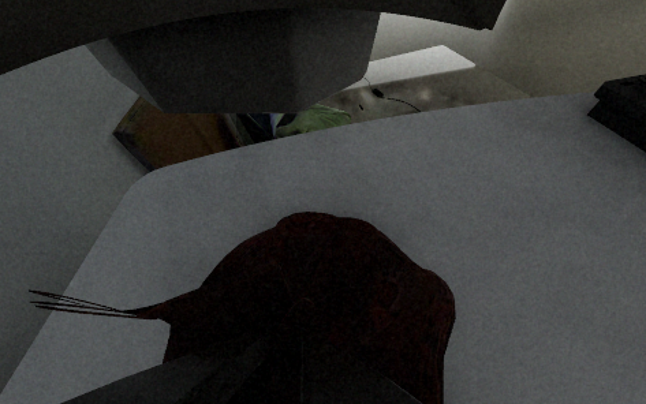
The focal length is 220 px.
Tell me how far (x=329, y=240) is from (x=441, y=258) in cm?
8.4

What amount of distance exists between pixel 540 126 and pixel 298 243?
0.277 metres

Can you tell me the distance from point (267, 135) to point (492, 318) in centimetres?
101.3

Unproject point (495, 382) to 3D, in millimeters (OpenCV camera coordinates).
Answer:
(89, 95, 116)

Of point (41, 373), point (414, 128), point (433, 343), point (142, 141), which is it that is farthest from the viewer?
point (142, 141)

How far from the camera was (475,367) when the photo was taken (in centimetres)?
12.1

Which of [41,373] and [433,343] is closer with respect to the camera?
[433,343]

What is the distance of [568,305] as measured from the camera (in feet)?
0.445

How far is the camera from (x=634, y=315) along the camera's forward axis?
0.130 metres

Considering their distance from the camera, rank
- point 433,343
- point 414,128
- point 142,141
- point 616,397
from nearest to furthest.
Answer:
point 433,343 → point 616,397 → point 414,128 → point 142,141

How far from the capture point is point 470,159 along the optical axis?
21.9cm

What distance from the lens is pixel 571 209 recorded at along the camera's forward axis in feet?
0.574

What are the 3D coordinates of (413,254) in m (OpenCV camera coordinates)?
(0.065, 0.039, 0.165)

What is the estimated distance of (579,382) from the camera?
0.114m

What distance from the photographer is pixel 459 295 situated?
0.473 ft

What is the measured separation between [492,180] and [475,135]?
0.212 feet

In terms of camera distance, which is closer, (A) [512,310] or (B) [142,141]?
(A) [512,310]

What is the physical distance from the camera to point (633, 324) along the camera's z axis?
127mm

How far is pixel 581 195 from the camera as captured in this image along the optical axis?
0.595 feet

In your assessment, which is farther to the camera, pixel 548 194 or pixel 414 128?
pixel 414 128

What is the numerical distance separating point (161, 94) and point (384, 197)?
191mm

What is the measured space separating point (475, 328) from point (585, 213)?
5.02 inches

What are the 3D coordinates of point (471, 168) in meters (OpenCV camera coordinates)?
(0.136, -0.030, 0.211)
